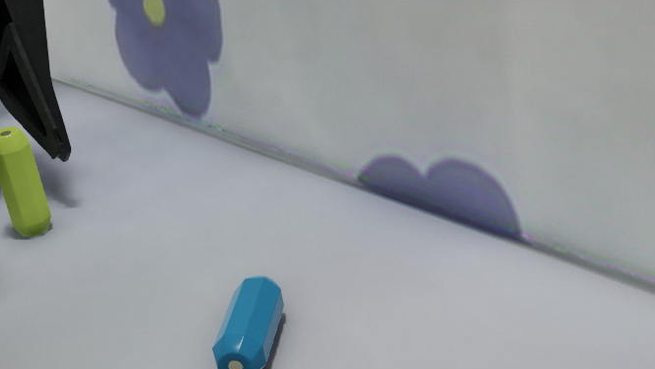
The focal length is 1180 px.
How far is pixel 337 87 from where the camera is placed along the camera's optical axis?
0.535 meters

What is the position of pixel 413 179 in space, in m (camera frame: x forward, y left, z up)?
(0.518, -0.038, 0.002)

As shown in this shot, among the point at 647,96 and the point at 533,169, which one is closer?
the point at 647,96

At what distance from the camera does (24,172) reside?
0.539 metres

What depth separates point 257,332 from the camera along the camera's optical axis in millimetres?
417

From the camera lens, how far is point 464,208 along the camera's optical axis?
49.9cm

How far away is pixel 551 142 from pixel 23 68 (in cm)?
25.6

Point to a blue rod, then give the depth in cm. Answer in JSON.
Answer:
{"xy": [260, 313], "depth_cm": 42.7}

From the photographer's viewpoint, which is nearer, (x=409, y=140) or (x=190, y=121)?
(x=409, y=140)

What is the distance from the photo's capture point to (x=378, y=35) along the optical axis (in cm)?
50.1

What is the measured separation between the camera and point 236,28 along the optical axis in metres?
0.573

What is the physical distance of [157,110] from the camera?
0.675 m

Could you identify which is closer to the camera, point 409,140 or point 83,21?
point 409,140

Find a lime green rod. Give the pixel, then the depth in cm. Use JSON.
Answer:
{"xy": [36, 217], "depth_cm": 54.9}

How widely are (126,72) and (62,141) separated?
13.7 cm

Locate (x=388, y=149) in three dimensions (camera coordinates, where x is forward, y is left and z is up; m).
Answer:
(0.524, -0.027, 0.016)

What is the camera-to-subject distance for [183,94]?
0.642 metres

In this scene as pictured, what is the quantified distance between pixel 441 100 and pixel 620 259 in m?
0.098

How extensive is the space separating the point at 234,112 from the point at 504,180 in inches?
7.14
